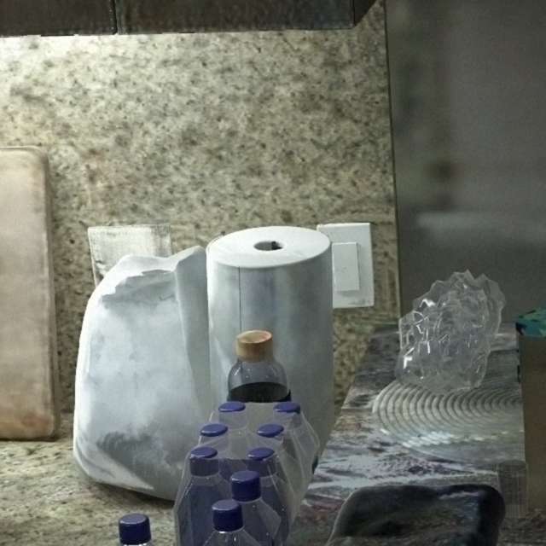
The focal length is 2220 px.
Measure how far the clear plastic bag near (438, 363) and pixel (305, 304) are from each other.
Approx. 20 centimeters.
How far apart, point to point, are pixel (395, 421) and pixel (108, 383)?
Approx. 36 centimeters.
From this vantage point, how far off is the clear plastic bag near (438, 363)?
Approx. 254 centimeters.
Along the viewing direction, how far away is pixel (157, 542)?
Approx. 257 centimeters.
Say the depth of pixel (305, 304).
Approx. 266 centimeters.
